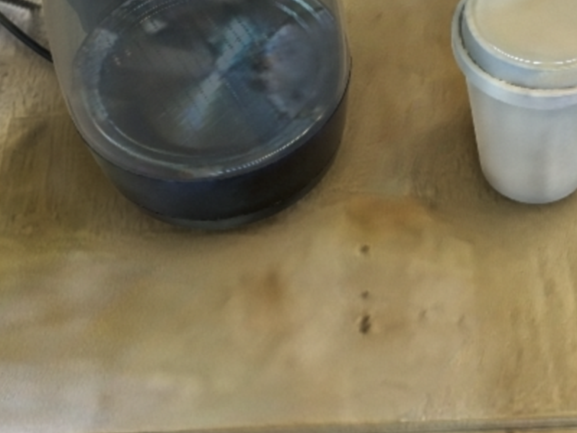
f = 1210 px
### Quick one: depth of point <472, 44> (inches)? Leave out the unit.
22.4

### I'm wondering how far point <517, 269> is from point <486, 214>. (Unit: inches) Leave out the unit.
1.5

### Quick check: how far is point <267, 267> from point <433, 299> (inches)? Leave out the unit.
3.5

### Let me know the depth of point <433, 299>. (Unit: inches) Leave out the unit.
24.6

